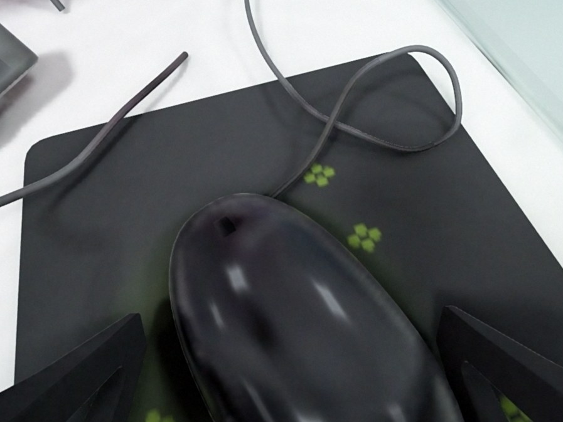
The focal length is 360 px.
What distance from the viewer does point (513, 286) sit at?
0.12m

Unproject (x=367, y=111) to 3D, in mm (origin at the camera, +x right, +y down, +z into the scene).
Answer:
(38, -44, 155)

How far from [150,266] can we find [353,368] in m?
0.08

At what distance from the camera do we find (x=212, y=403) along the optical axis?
0.09 metres

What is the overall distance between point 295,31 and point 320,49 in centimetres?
1.9

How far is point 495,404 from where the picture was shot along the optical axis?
0.296ft

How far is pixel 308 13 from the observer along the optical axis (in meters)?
0.19

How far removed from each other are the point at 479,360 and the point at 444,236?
0.05 m

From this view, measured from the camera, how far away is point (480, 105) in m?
0.16

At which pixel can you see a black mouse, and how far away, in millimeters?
(328, 410), 77 millimeters

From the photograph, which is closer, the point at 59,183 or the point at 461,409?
the point at 461,409

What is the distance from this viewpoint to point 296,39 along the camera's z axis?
180 mm

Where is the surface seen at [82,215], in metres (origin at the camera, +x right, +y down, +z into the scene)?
(-0.077, 0.001, 0.139)

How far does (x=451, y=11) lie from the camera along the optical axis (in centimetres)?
18.0

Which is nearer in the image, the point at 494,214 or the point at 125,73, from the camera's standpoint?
the point at 494,214

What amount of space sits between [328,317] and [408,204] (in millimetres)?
67

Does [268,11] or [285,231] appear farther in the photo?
[268,11]

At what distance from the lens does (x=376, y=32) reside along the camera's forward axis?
180 mm
